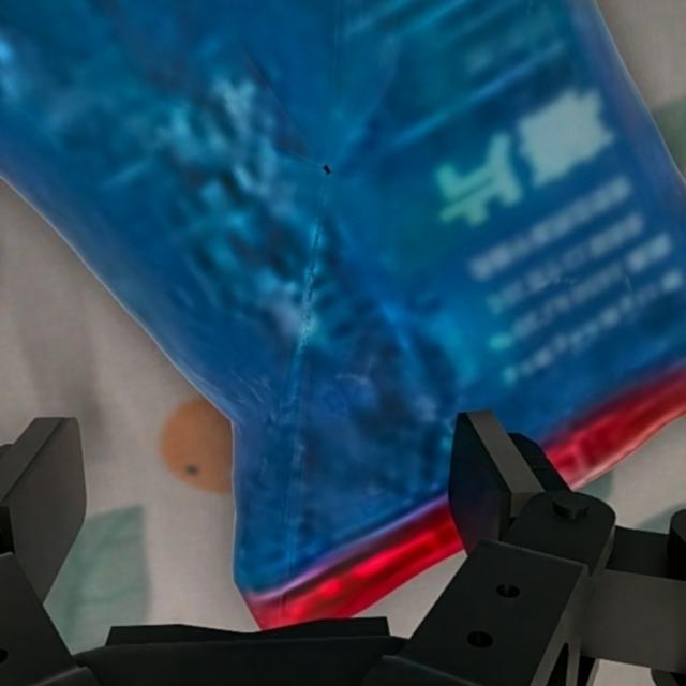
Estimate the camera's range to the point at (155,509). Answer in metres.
0.176 metres
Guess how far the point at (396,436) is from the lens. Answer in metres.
0.150 metres
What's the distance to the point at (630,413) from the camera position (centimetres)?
16.0 centimetres
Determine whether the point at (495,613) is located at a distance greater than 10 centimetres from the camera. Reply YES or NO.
NO
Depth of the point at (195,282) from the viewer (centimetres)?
13.1 centimetres
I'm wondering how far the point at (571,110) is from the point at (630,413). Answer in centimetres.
6.3 centimetres
